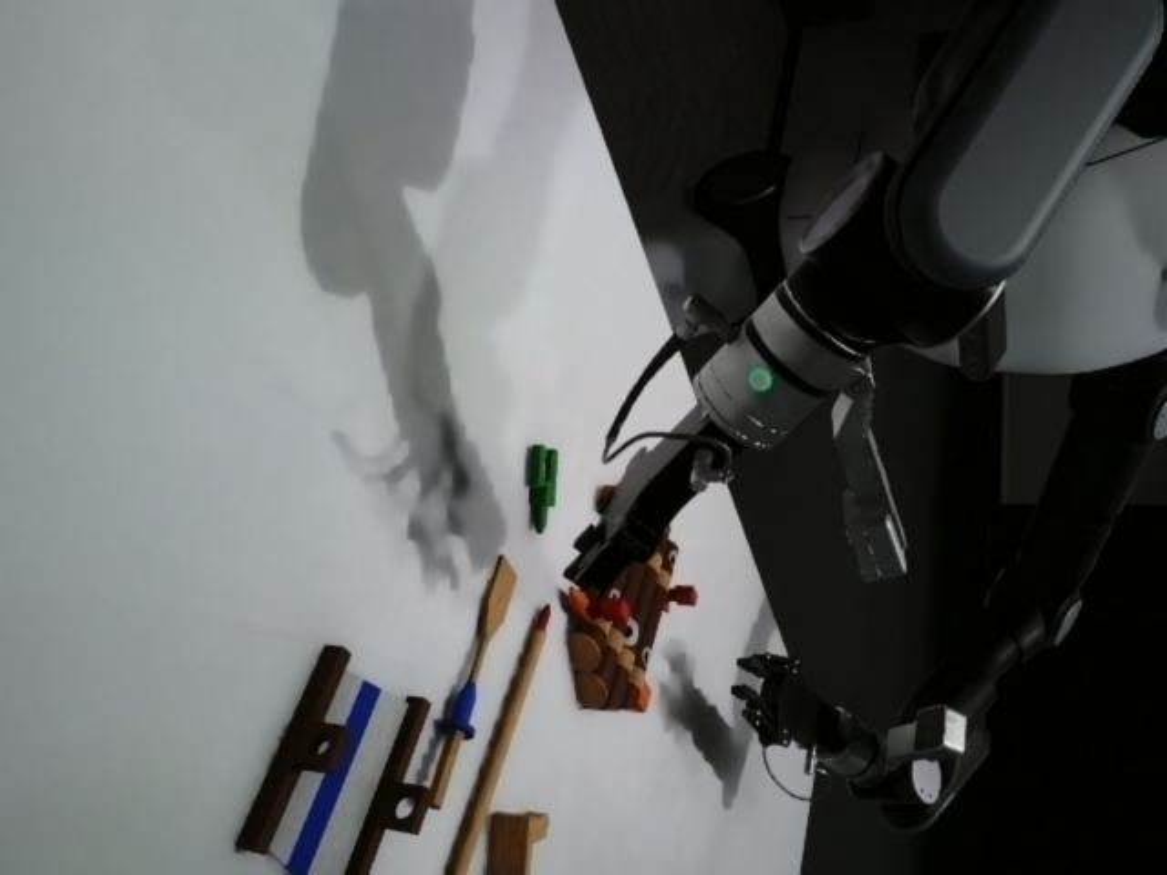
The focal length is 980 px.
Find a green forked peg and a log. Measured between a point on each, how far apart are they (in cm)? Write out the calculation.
Green forked peg: at (547, 482), depth ≈ 72.5 cm
Log: at (584, 635), depth ≈ 76.1 cm
Gap in the image plane ≈ 12.4 cm
Depth gap = 76.1 − 72.5 = 3.6 cm
Total distance = √(gap in the image plane² + depth gap²) = √(12.4² + 3.6²) = 12.9 cm
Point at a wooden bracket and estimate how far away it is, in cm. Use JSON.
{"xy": [526, 826], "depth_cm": 65.4}
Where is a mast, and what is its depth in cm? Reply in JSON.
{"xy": [476, 819], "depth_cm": 63.1}
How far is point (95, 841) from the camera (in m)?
0.394
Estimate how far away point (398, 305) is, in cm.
58.1
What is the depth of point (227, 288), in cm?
46.1
